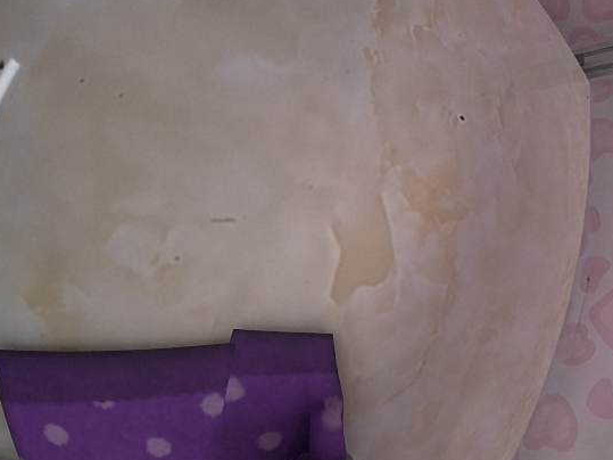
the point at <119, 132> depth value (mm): 87
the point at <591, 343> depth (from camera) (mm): 206
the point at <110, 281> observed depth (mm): 88
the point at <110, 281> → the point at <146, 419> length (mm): 45
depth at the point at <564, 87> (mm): 208
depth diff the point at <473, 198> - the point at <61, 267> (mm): 69
